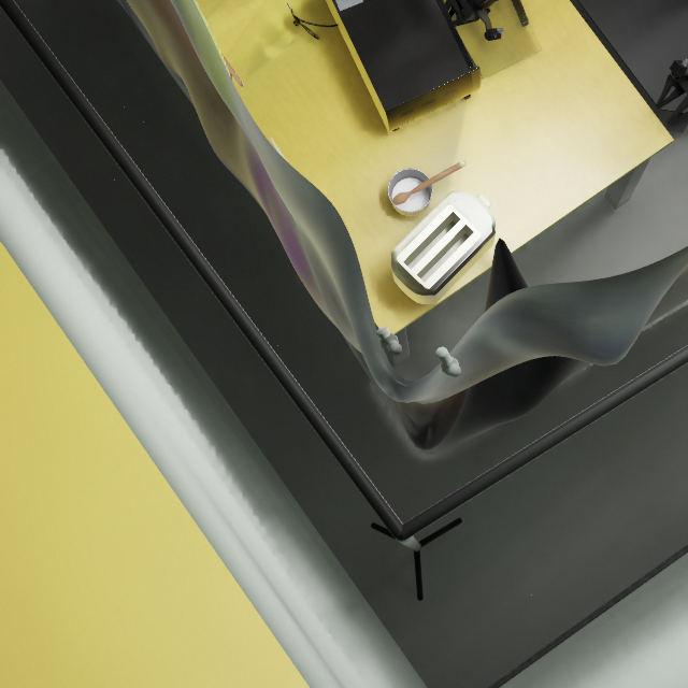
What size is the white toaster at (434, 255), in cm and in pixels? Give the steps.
Physical size ≈ 27.8 cm
Endpoints: (401, 289), (490, 200)
Size in pixels = sqrt((490 - 401)^2 + (289 - 200)^2) = 126 px
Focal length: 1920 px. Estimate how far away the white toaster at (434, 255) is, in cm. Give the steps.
Depth = focal length * physical size / size in pixels = 1920 * 27.8 / 126 = 423.6 cm
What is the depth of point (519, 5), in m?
4.367
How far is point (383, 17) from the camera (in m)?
4.219
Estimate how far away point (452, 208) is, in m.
4.201
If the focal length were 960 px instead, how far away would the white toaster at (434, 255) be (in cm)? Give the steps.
Depth = focal length * physical size / size in pixels = 960 * 27.8 / 126 = 211.8 cm
